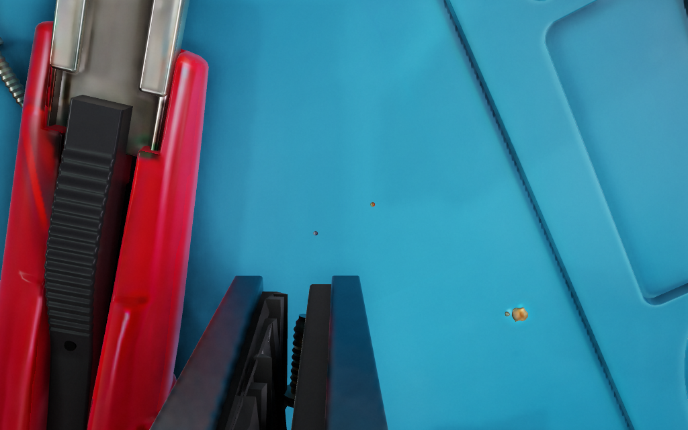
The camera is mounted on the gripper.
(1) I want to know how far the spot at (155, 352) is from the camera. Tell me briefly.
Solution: Roughly 3.9in.
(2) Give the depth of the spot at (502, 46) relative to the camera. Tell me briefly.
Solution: It's 3.9in away.
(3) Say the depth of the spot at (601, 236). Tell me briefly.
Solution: 4.3in.
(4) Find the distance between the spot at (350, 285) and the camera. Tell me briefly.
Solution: It's about 3.0in away.
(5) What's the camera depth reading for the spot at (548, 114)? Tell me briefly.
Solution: It's roughly 4.0in from the lens.
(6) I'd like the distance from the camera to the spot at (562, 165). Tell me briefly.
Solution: It's roughly 4.2in from the lens.
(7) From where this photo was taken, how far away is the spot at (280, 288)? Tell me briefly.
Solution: It's 4.6in away.
